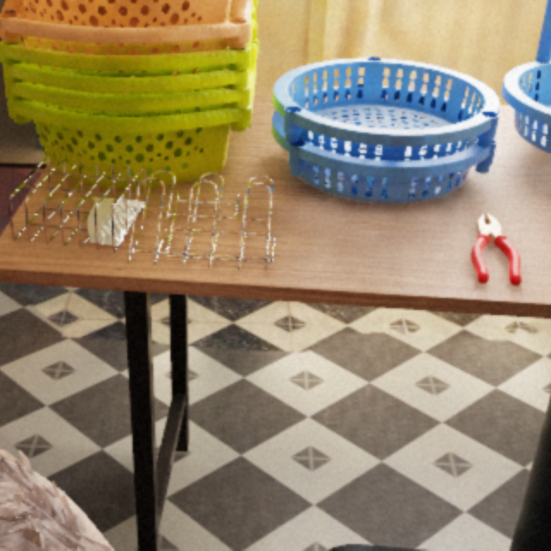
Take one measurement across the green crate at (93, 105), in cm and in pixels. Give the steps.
Actual size ≈ 31.1 cm
Edges: (6, 97), (249, 103)
Size in pixels = sqrt((249 - 6)^2 + (103 - 97)^2) = 243 px
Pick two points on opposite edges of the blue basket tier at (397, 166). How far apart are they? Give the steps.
Actual size ≈ 23.6 cm
Edges: (287, 152), (468, 175)
Size in pixels = sqrt((468 - 287)^2 + (175 - 152)^2) = 182 px
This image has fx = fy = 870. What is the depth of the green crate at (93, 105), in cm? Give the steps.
Distance = focal length * actual size / size in pixels = 870 * 31.1 / 243 = 111.3 cm
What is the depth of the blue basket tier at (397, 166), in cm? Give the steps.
Distance = focal length * actual size / size in pixels = 870 * 23.6 / 182 = 112.8 cm
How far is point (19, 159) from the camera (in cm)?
216.7
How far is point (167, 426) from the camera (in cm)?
159.2
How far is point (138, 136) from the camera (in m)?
1.09
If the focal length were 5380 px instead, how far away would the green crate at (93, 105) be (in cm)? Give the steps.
Distance = focal length * actual size / size in pixels = 5380 * 31.1 / 243 = 688.6 cm
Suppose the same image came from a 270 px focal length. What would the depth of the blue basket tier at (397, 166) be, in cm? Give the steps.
Distance = focal length * actual size / size in pixels = 270 * 23.6 / 182 = 35.0 cm
